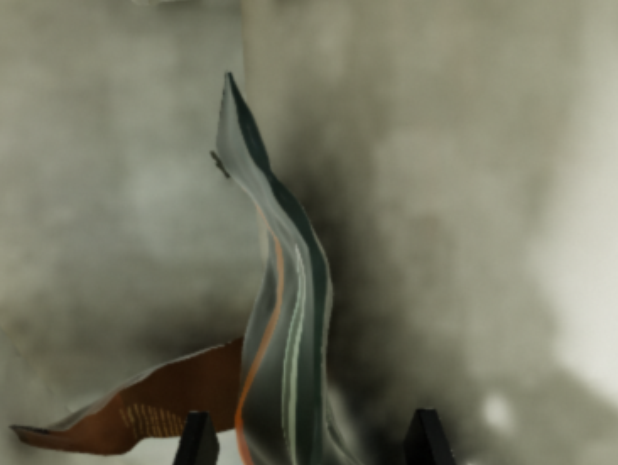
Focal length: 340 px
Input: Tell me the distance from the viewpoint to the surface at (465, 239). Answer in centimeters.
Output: 7.5
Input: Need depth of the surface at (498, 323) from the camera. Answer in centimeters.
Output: 7.0
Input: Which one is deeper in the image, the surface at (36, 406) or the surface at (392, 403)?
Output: surface at (36, 406)
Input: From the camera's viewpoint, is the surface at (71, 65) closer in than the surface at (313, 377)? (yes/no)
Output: No.
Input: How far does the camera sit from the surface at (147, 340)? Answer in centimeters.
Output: 25.0
